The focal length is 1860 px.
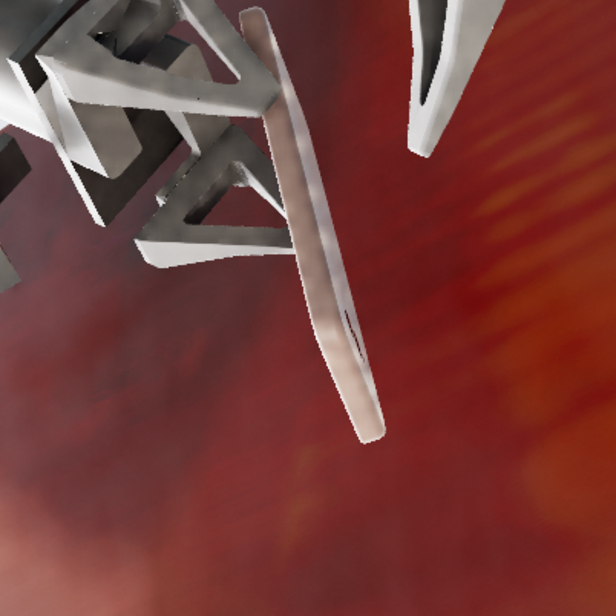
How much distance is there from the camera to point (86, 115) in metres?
0.71

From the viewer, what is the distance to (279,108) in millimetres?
673

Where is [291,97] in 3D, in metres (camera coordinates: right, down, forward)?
(-0.006, -0.081, 0.716)

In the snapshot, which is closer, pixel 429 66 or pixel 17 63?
pixel 429 66

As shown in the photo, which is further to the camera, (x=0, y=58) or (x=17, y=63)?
(x=0, y=58)

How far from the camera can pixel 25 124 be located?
0.76 metres

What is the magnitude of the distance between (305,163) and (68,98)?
0.313ft

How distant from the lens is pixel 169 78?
0.68m

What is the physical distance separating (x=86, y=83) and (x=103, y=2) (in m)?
0.03

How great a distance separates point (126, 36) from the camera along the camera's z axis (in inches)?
27.36

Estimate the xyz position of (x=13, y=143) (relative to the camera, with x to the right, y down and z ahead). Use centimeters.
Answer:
(-11.7, -6.5, 73.9)

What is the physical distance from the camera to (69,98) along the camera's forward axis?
70.0cm

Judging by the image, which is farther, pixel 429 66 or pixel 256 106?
pixel 256 106

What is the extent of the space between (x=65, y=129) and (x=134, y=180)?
61mm

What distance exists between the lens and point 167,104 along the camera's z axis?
0.68 m

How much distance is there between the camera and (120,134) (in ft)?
2.40

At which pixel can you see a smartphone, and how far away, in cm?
(357,394), 64.0 cm

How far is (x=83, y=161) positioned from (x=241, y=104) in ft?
0.31
